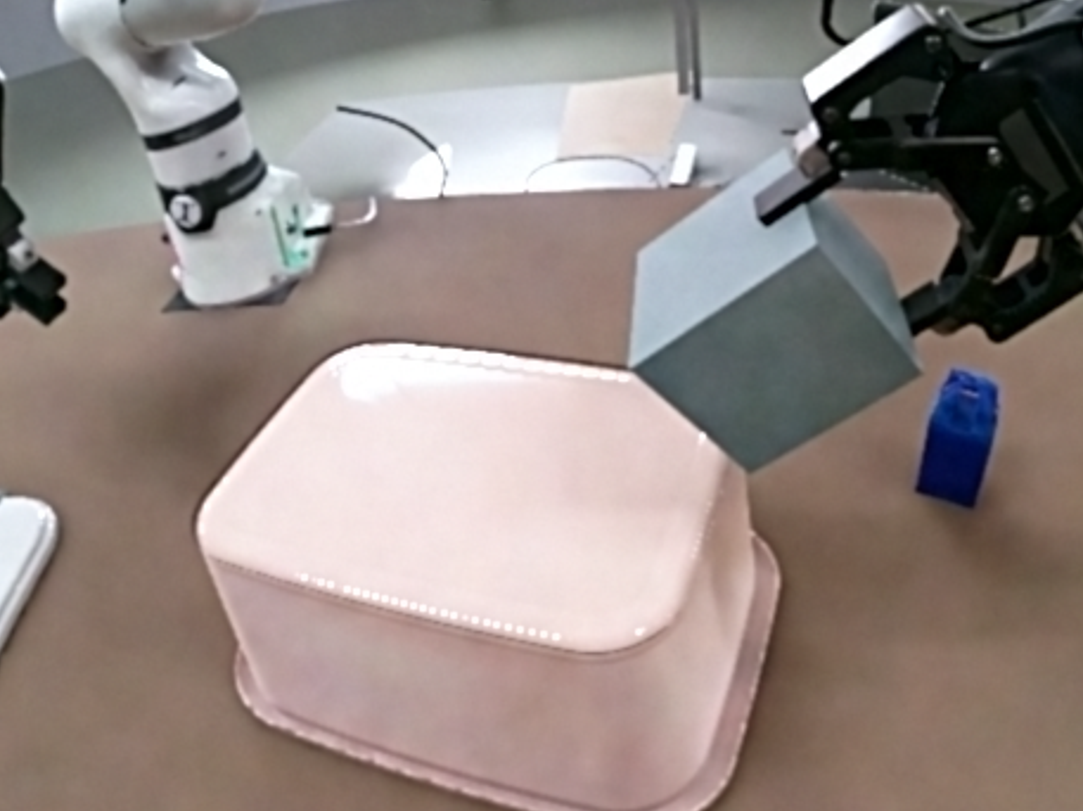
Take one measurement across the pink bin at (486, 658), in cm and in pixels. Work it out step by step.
Physical span ≈ 34.0 cm
Edges: (206, 492), (767, 640)
Span in pixels = √((767 − 206)² + (640 − 492)²) = 580 px
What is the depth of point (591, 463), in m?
0.442
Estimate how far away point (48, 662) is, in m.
0.538
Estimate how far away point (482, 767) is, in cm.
44.3
